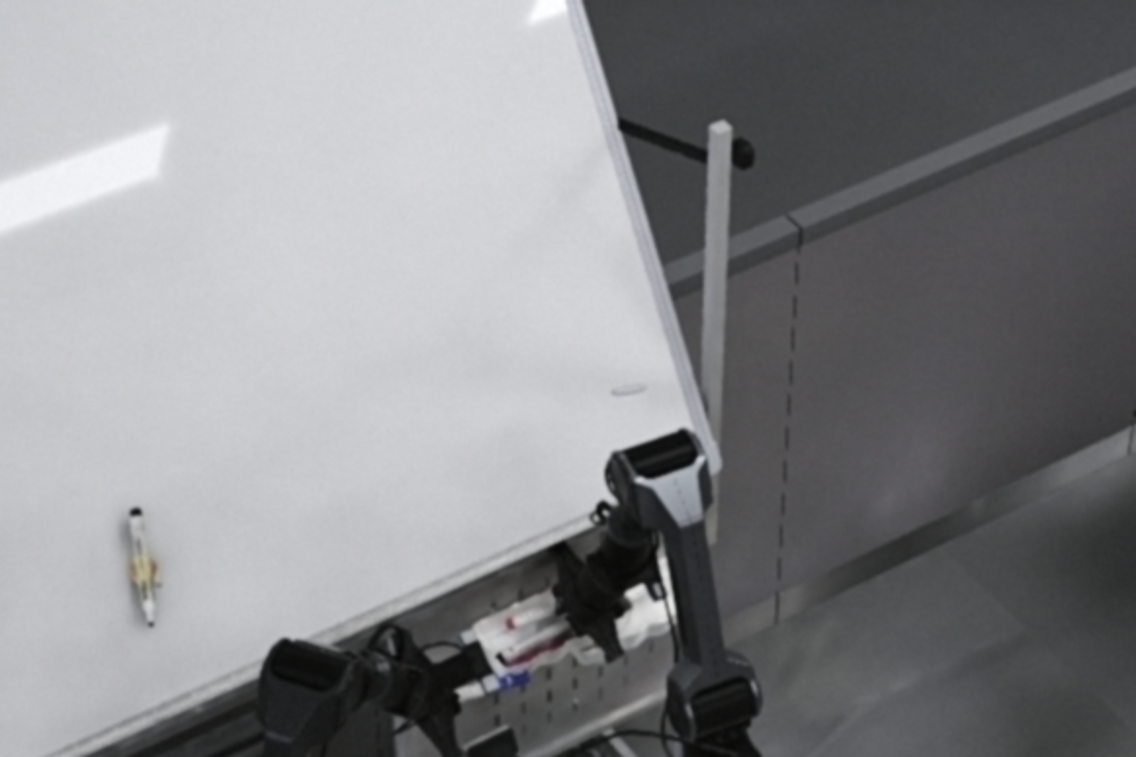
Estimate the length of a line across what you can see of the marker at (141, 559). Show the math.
Real size ≈ 11.1 cm
Edges: (129, 515), (154, 608)
Size in pixels = √((154 − 129)² + (608 − 515)²) = 96 px
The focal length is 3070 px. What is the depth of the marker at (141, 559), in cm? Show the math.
Depth = focal length × real size ÷ size in pixels = 3070 × 11.1 ÷ 96 = 355.0 cm
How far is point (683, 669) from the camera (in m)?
3.44
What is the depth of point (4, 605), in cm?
344.2
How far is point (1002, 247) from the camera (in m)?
4.46
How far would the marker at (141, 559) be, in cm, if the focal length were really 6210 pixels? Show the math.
Depth = focal length × real size ÷ size in pixels = 6210 × 11.1 ÷ 96 = 718.0 cm
